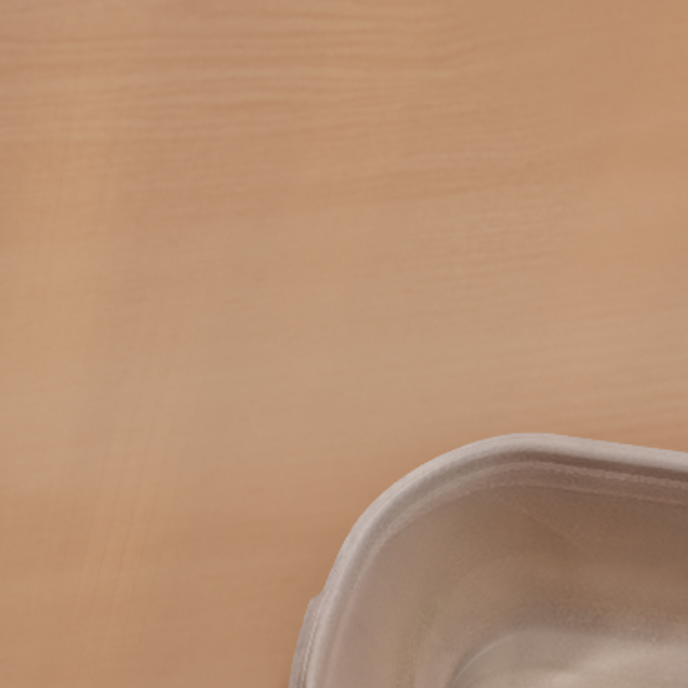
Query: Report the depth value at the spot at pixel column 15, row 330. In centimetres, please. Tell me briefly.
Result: The depth is 104.5 centimetres.
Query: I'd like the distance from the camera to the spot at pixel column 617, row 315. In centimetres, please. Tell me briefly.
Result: Looks like 102.5 centimetres.
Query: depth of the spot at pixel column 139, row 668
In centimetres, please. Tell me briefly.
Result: 99.7 centimetres from the camera.
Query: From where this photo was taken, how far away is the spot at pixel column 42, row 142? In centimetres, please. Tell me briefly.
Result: About 107.0 centimetres.
